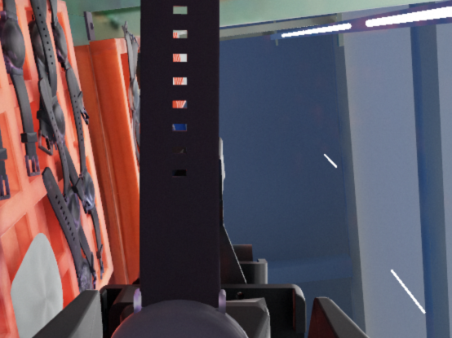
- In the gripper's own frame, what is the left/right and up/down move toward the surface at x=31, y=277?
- Left: 14.1 cm / down: 20.0 cm
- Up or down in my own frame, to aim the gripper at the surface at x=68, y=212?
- Down
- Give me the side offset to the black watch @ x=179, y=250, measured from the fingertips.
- Left: 0.8 cm
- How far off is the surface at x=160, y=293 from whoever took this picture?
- 15.5 cm
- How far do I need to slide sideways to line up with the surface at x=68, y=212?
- Left: 14.1 cm
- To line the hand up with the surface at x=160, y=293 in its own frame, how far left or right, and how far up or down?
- Left: 1.4 cm / down: 2.8 cm
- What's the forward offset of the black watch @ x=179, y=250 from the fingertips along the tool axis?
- 4.2 cm
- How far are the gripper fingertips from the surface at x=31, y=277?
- 34.3 cm
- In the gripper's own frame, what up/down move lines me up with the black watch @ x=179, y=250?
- Down: 1.6 cm
